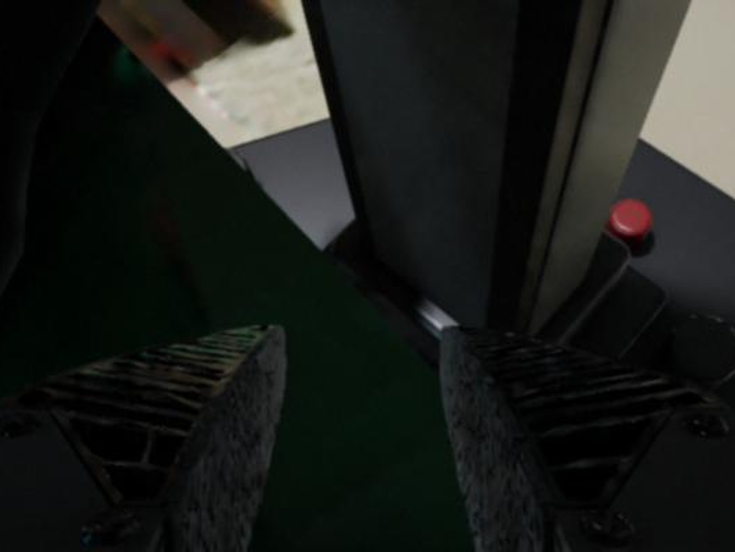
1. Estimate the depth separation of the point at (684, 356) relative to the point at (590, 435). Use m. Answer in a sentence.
How much farther the point at (684, 356) is than the point at (590, 435) from the camera: 0.520 m.
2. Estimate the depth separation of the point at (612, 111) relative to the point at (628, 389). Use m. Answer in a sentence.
How much farther the point at (612, 111) is than the point at (628, 389) from the camera: 0.231 m.
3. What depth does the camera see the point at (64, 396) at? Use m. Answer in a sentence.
The z-distance from the camera to the point at (64, 396) is 0.094 m.
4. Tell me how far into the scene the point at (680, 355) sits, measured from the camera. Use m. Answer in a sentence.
Looking through the camera, the point at (680, 355) is about 0.608 m away.
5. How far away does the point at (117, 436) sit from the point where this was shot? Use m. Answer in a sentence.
The picture puts the point at (117, 436) at a depth of 0.088 m.
